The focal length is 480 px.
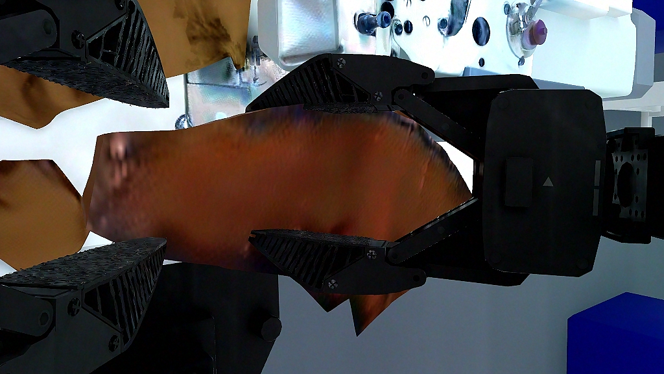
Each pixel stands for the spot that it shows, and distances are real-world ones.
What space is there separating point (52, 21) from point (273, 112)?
0.395 ft

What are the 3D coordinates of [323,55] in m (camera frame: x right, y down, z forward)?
(-0.004, -0.065, 0.237)

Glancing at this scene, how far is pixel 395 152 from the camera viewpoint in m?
0.304

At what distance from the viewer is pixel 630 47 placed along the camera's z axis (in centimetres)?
54.9

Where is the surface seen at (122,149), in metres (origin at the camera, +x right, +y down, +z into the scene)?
(-0.087, -0.016, 0.200)

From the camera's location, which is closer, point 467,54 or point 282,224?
point 282,224

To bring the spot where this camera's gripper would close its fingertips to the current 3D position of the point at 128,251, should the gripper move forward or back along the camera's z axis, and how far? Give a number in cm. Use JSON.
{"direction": "back", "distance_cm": 3.1}

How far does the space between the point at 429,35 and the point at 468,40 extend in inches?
1.77

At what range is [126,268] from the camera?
0.483ft

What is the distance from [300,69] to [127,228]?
0.111 meters

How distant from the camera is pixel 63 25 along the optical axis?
0.115m

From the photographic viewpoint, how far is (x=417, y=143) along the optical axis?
1.045 feet

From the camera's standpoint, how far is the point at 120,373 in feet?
2.679

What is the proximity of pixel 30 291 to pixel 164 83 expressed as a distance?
8.8 cm

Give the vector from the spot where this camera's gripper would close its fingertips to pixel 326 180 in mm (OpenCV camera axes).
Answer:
(67, 2, 75)

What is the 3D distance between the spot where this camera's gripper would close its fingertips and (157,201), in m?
0.021

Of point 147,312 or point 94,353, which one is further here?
point 147,312

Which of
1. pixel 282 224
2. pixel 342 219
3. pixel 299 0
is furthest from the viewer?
pixel 299 0

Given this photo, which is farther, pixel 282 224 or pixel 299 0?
pixel 299 0

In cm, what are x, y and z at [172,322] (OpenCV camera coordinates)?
(-30.8, 26.1, 92.6)

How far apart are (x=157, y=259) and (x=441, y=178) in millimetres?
227

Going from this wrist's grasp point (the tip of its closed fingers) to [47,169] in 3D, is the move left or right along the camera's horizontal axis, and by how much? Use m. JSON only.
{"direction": "left", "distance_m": 0.149}

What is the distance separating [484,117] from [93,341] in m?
0.182

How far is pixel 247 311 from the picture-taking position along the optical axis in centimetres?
103.1

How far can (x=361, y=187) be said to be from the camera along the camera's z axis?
0.295 metres

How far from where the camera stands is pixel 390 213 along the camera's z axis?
1.052 ft

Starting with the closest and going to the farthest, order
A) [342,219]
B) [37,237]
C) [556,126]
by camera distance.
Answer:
[556,126]
[342,219]
[37,237]
